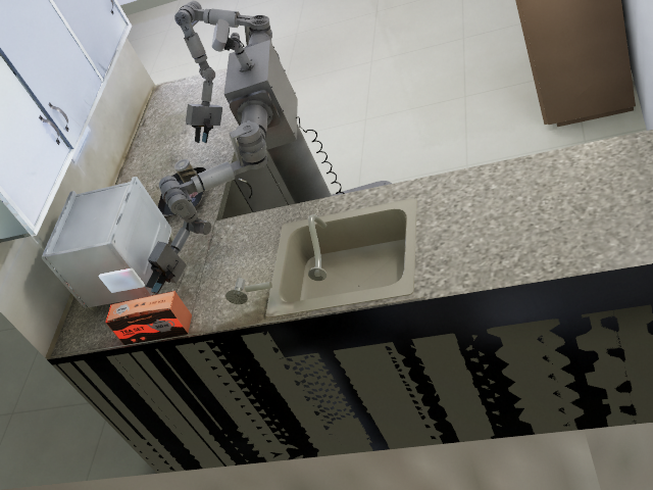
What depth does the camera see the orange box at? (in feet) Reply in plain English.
Roughly 9.9 ft.

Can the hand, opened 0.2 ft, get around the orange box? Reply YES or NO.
NO.

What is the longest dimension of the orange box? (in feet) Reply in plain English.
Probably 0.9 ft.

